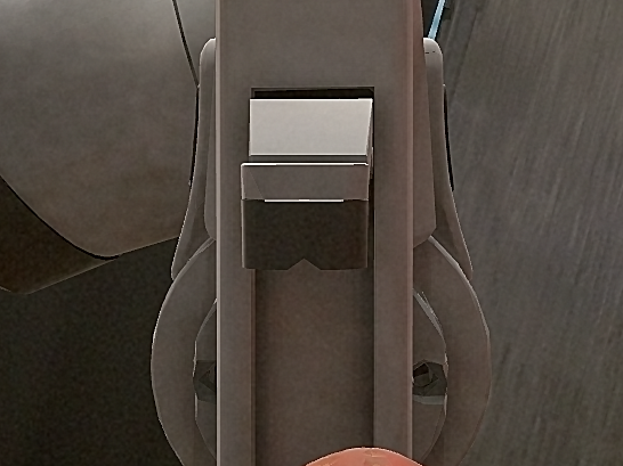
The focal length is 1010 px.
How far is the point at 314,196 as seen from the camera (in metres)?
0.136

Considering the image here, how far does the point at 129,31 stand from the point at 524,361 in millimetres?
1618

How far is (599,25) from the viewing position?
1.787 metres

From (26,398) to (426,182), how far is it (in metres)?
1.658

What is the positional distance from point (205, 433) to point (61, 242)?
0.356ft

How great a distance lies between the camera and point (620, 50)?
1.790m

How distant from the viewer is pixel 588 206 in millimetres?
1813

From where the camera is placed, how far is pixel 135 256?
1.792 m

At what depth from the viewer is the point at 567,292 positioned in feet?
5.991

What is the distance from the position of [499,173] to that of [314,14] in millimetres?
1669

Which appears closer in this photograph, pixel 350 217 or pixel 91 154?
pixel 350 217

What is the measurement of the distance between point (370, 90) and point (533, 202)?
1.674m

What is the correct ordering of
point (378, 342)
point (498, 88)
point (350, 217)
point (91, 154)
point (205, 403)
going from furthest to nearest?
1. point (498, 88)
2. point (91, 154)
3. point (205, 403)
4. point (378, 342)
5. point (350, 217)

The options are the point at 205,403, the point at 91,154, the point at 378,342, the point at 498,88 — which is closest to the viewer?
the point at 378,342

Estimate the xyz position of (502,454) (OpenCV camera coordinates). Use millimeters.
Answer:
(347, 401, 1852)

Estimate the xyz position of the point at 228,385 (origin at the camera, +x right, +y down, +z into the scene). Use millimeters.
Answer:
(-15, 28, 186)

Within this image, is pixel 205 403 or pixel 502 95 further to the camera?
pixel 502 95

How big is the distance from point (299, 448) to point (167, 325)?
0.256 feet

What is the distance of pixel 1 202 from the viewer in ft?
1.029

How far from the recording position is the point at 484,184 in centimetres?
181.5

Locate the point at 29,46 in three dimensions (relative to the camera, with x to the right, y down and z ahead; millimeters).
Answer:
(-88, -58, 313)

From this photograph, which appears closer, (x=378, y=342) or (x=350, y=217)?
(x=350, y=217)

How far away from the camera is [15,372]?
1.802 meters
